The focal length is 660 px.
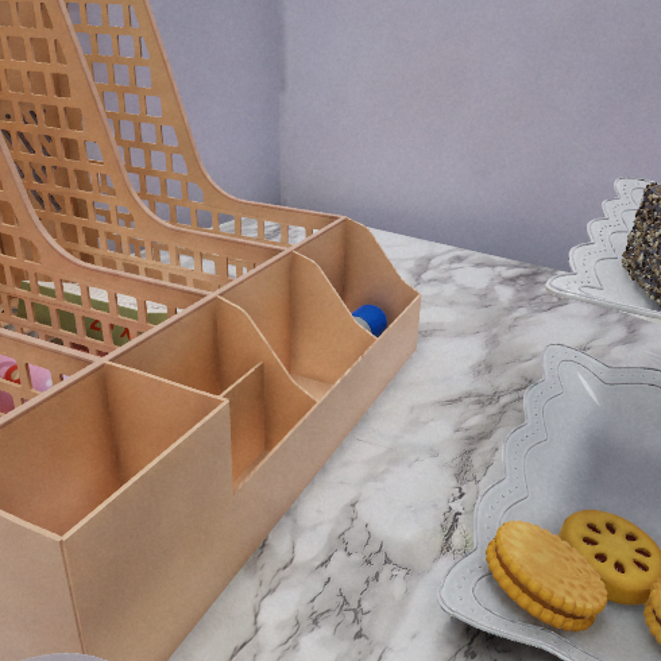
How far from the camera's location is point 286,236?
495mm

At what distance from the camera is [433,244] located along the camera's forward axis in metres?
0.702

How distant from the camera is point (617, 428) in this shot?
0.391 metres

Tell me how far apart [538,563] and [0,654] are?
0.652 ft

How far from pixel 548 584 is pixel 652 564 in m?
0.069

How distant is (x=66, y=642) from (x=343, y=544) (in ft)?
0.443

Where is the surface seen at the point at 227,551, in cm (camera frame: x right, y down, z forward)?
(-4.3, 9.3, 27.6)

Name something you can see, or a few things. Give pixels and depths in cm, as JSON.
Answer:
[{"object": "round sandwich cookie", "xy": [524, 556], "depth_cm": 25.3}]

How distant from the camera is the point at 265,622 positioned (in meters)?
0.267

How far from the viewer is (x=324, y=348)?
16.51 inches

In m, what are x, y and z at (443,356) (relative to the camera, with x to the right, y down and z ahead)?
(0.082, 0.020, 0.476)

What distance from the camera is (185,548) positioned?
0.244m

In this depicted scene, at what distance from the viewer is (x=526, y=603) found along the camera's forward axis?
0.243 meters

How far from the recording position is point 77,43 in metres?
0.412

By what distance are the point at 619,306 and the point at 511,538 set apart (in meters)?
0.110
